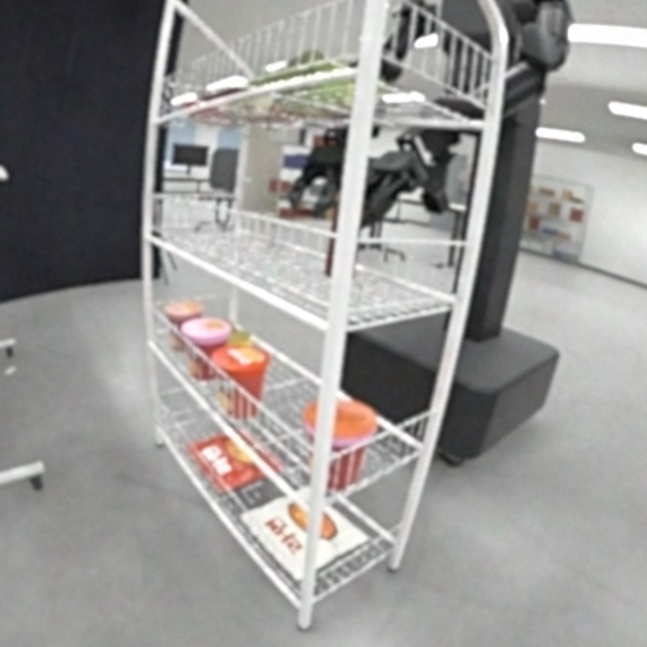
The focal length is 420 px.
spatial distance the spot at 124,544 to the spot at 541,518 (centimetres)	105
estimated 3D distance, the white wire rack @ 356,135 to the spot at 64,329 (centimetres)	196
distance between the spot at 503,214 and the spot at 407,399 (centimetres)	63
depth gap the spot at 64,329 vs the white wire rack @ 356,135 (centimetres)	145
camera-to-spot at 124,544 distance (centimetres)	76
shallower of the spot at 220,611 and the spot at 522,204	spot at 220,611
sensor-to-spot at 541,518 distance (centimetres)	95
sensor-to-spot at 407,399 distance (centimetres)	118
